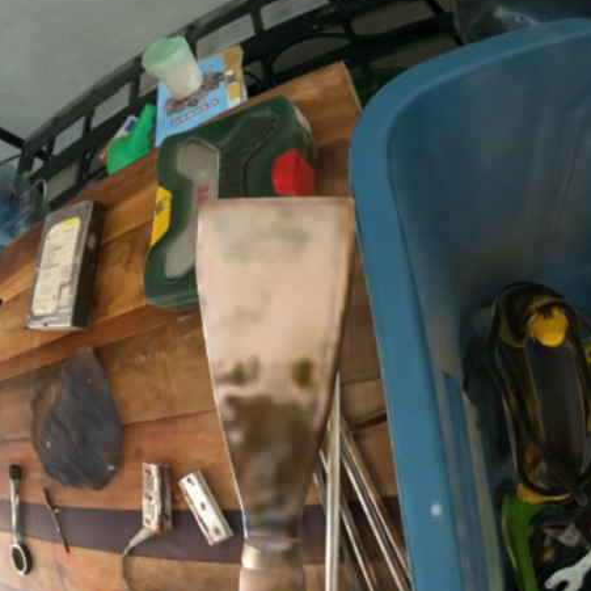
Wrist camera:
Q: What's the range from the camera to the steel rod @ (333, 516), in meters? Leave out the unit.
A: 0.27
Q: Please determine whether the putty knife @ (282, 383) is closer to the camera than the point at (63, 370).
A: Yes
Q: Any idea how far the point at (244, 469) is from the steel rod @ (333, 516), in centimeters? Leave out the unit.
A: 20
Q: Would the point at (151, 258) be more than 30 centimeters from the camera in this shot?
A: Yes
